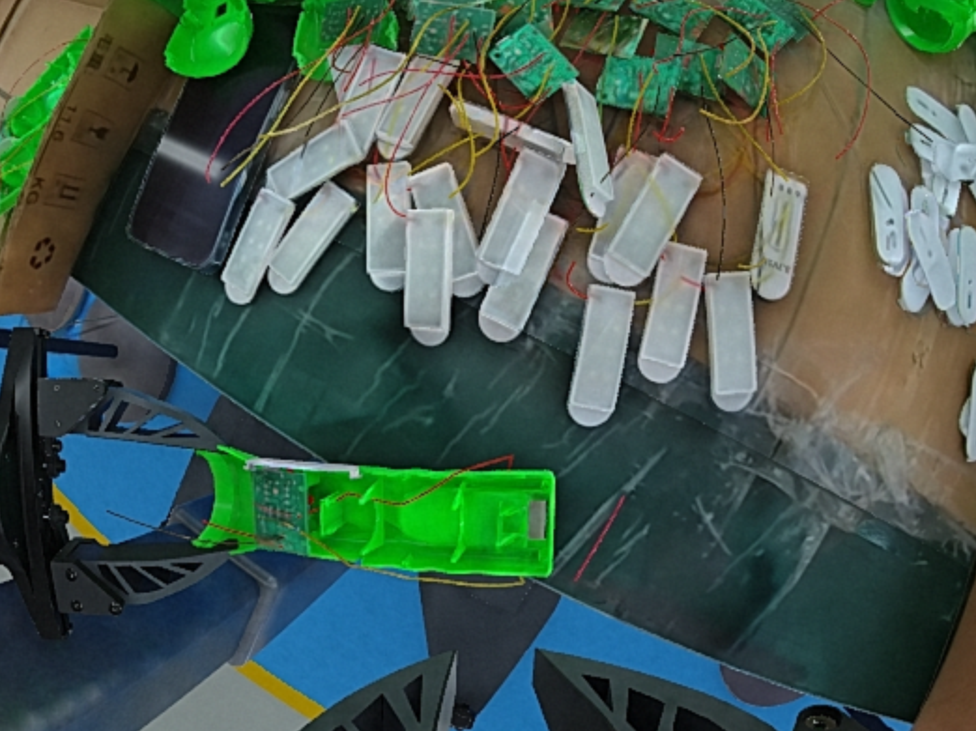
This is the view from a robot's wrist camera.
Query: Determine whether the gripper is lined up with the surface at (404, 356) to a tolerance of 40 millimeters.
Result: no
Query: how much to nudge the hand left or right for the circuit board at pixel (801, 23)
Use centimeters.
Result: right: 16.9 centimeters
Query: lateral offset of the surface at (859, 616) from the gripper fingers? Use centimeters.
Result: right: 20.5 centimeters
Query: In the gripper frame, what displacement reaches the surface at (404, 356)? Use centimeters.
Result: left: 2.6 centimeters, up: 8.3 centimeters and forward: 12.7 centimeters
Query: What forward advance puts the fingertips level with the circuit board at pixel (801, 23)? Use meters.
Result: approx. 0.059 meters
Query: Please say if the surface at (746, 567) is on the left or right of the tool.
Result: right
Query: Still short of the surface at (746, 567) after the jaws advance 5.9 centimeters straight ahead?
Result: yes
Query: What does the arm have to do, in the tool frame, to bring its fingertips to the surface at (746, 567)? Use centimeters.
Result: right: 13.1 centimeters, down: 1.9 centimeters and forward: 9.6 centimeters
